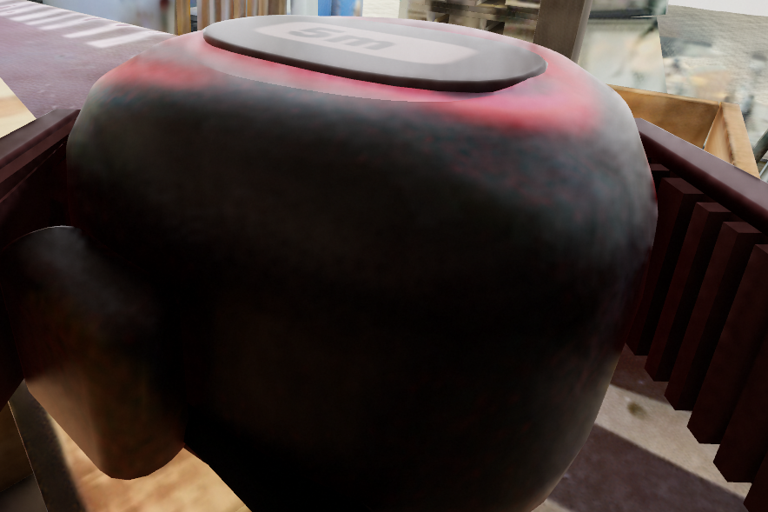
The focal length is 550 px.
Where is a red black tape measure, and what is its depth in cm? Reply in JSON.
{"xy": [342, 309], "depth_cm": 4.1}
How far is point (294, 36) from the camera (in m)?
0.073
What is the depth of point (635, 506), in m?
0.285
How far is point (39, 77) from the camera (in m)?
0.832
